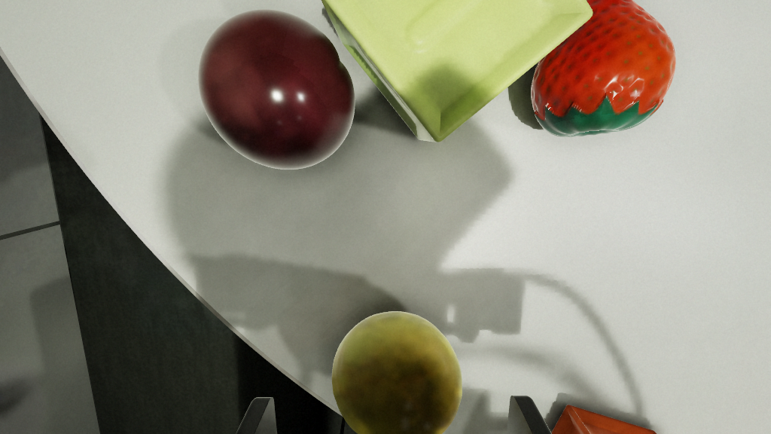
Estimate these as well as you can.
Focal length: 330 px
[request] Could you estimate how far pixel column 172, row 222 is from the camera? Use mm. Answer in a sentence.
[reply] The camera is 157 millimetres from pixel column 172, row 222.
[request] Pixel column 175, row 49 is the target. How far do I shift sideways and vertically to align? Use mm. Answer in a sentence.
[reply] Move 93 millimetres left and 137 millimetres up.
[request] How far must the end effector travel sideways and vertically to aim directly at pixel column 172, row 222? Use mm. Answer in a sentence.
[reply] That's 105 millimetres left and 61 millimetres up.
[request] Should the TCP slide left or right to align with pixel column 565, row 282? Tell me briefly.
[reply] Right!
[request] If the hand keeps moving straight where it points, how far until the fingertips are level with pixel column 565, row 282? Use mm. Tell me briefly.
[reply] 37 millimetres or so.
[request] vertical offset, wrist-cam image, gripper line to pixel column 565, row 282
Use mm. Tell me briefly.
[reply] 31 millimetres up in the tool frame.
[request] Depth to pixel column 175, row 49, please. Use mm. Tell me briefly.
[reply] Somewhere near 140 millimetres.
